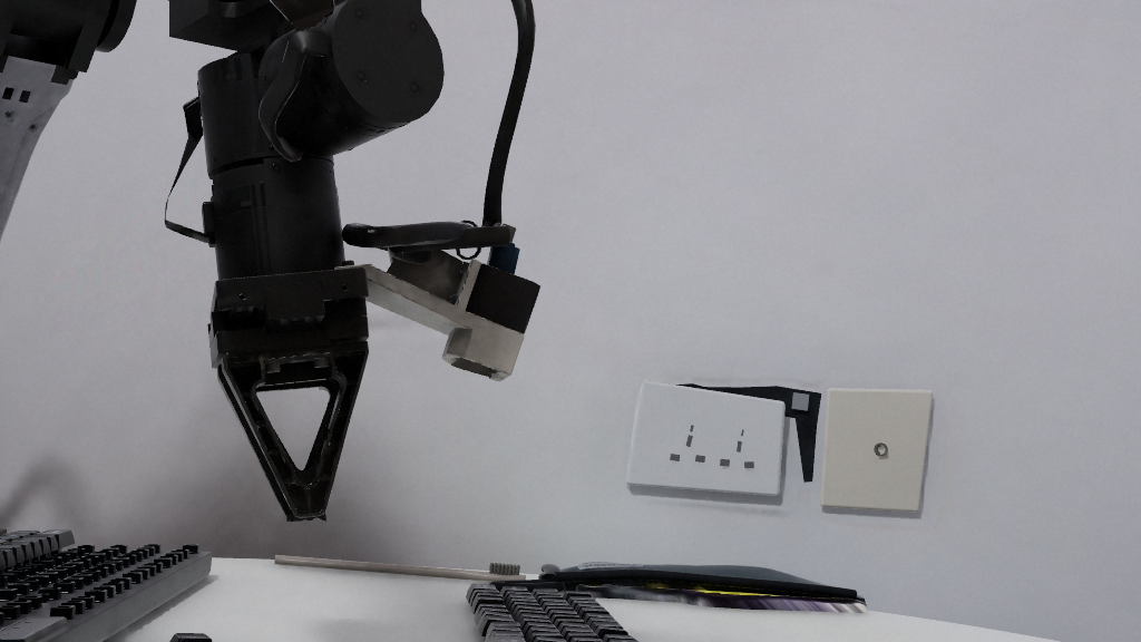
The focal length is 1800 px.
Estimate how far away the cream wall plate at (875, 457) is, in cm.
133.5
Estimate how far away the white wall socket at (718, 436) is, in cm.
134.8
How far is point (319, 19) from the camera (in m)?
0.560
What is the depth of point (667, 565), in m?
1.199
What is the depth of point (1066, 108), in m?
1.362
